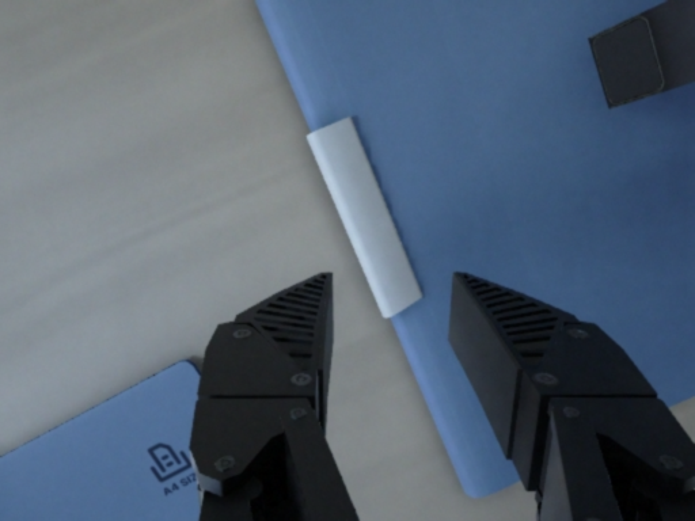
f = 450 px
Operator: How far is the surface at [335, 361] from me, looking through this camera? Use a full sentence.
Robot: In camera coordinates, the surface at [335, 361] has a depth of 22.8 centimeters.
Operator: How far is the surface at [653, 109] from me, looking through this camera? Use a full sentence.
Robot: In camera coordinates, the surface at [653, 109] has a depth of 21.1 centimeters.
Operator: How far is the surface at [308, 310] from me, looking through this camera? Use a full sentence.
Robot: In camera coordinates, the surface at [308, 310] has a depth of 13.1 centimeters.
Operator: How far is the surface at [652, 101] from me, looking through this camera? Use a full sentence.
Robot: In camera coordinates, the surface at [652, 101] has a depth of 21.1 centimeters.
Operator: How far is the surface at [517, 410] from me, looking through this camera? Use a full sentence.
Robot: In camera coordinates, the surface at [517, 410] has a depth of 10.4 centimeters.
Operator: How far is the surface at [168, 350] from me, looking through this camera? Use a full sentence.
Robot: In camera coordinates, the surface at [168, 350] has a depth of 22.2 centimeters.
